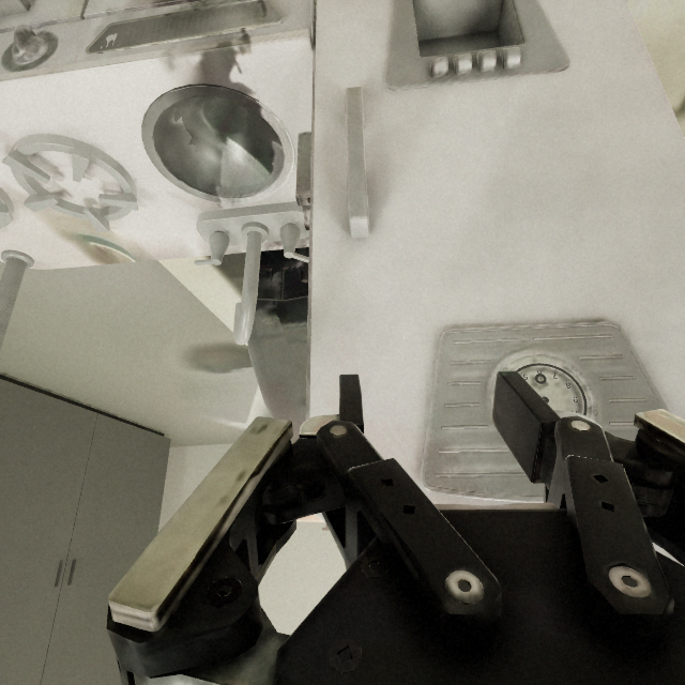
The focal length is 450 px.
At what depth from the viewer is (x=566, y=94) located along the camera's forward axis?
1.062 feet

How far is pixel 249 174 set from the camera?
0.57 metres

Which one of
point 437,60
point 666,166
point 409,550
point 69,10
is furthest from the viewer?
point 69,10

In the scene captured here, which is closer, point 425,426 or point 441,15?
point 425,426

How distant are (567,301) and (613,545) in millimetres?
212

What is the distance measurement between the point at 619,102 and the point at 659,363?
0.648 ft

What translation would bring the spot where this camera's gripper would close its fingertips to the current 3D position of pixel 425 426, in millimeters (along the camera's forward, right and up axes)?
(71, 13, -26)

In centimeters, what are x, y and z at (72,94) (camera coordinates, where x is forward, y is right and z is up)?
(43.6, -26.4, 24.2)

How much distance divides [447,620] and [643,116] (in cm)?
36.7

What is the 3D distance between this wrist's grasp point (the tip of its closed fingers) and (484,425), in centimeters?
8.1

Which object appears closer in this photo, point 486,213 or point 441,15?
point 486,213

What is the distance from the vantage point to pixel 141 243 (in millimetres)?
660

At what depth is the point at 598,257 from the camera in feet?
0.89

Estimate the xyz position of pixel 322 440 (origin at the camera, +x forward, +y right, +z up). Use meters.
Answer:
(0.117, -0.005, -0.026)

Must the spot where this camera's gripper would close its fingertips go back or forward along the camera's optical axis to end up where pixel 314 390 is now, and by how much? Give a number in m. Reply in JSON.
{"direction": "forward", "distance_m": 0.087}

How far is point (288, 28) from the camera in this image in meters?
0.40

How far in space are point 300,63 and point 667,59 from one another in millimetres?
889

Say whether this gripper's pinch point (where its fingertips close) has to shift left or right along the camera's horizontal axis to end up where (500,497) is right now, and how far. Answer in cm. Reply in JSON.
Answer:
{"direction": "right", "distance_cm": 4.6}

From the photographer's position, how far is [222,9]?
428 millimetres

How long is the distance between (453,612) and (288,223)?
57.2cm

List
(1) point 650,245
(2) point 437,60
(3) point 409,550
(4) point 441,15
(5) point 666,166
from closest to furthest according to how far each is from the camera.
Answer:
(3) point 409,550 < (1) point 650,245 < (5) point 666,166 < (2) point 437,60 < (4) point 441,15

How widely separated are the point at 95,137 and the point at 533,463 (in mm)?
541

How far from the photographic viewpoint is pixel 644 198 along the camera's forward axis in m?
0.28

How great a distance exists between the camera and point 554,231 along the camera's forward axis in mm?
280

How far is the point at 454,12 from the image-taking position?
40.3cm

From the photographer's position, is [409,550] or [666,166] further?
[666,166]

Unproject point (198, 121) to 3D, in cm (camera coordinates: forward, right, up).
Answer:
(53.2, -17.2, 26.4)
